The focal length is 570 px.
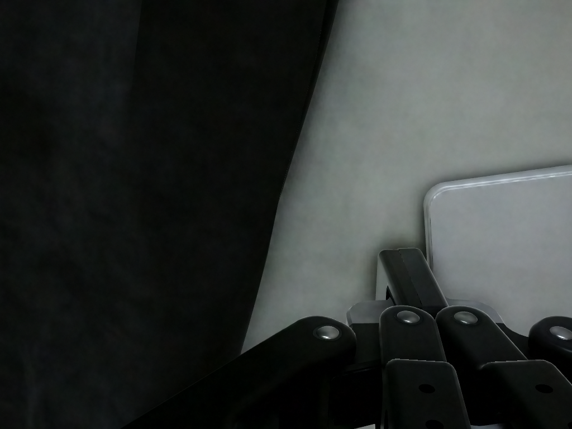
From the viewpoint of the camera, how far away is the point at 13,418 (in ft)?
0.449

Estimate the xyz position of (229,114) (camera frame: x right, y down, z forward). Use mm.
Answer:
(-11, -20, 114)

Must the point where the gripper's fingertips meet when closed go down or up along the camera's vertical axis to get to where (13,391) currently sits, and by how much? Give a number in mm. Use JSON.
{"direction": "down", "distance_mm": 24}

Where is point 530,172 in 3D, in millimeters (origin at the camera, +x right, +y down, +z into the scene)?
(67, -12, 156)

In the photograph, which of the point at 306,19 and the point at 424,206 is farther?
the point at 424,206

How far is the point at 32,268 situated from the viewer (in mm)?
124

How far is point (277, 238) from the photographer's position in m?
0.167

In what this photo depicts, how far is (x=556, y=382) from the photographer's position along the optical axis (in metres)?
0.094

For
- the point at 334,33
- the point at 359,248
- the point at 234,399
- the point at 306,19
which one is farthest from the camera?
the point at 359,248

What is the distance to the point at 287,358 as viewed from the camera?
0.108m

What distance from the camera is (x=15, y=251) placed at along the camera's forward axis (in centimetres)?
12.3

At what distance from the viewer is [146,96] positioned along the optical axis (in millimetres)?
102

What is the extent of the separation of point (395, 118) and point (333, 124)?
17 mm

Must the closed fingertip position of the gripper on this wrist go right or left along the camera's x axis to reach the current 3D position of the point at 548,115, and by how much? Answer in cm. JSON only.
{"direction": "right", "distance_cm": 3.8}

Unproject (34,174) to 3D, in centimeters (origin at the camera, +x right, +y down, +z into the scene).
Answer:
(-5.2, -0.8, 11.9)

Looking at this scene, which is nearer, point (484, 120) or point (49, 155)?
point (49, 155)

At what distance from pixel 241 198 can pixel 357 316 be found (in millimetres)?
40

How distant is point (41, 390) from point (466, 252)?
0.379 feet

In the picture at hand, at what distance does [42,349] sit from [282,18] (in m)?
0.089

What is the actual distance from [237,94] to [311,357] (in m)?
0.054

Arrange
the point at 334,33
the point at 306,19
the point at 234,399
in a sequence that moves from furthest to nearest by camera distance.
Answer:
the point at 334,33
the point at 306,19
the point at 234,399

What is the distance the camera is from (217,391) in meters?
0.098

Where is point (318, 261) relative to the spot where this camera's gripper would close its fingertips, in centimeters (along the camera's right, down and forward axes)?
(-2.3, -0.5, 0.1)

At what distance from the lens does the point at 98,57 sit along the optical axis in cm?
10.3

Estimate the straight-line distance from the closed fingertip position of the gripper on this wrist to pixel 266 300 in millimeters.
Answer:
40

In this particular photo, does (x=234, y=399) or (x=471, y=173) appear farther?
(x=471, y=173)

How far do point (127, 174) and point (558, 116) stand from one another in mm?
116
